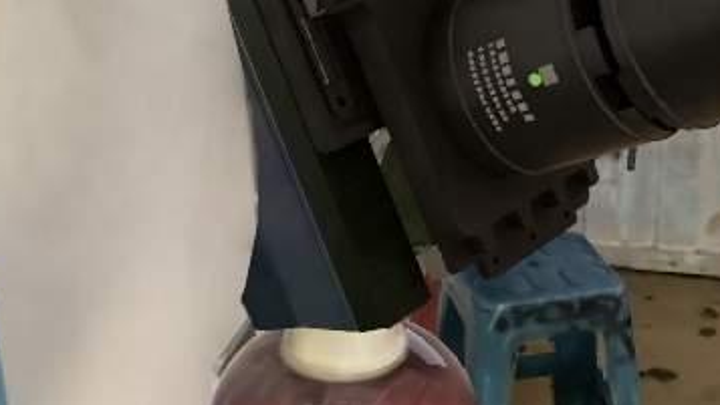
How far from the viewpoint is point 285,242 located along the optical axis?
1.100 feet

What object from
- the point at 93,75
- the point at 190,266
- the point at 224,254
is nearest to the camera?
the point at 93,75

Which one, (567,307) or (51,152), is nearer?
(51,152)

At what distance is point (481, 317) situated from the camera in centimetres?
194.8

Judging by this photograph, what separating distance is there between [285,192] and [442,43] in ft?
0.202

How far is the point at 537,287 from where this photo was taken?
198.7 centimetres

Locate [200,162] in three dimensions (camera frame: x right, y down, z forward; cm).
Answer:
(-15.8, -4.0, 112.6)

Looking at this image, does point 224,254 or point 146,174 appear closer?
point 146,174

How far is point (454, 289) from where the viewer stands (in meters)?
2.113

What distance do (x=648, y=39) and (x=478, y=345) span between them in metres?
1.733

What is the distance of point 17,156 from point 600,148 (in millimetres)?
572

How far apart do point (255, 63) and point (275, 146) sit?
0.024 metres

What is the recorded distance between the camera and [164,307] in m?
1.056

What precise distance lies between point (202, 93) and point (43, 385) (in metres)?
0.378

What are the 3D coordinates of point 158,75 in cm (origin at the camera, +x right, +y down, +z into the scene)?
(-18.0, -11.3, 100.6)

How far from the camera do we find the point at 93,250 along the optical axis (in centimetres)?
90.7

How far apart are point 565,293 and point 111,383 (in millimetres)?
1154

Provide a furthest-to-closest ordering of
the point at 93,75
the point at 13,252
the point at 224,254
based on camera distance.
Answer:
the point at 224,254 > the point at 93,75 > the point at 13,252

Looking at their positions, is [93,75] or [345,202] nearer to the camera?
[345,202]

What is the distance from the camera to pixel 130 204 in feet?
3.180

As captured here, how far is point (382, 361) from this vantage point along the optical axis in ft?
1.261

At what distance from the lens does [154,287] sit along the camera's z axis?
1.031 meters

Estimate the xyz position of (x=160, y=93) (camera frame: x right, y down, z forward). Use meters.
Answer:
(-0.179, -0.098, 1.014)
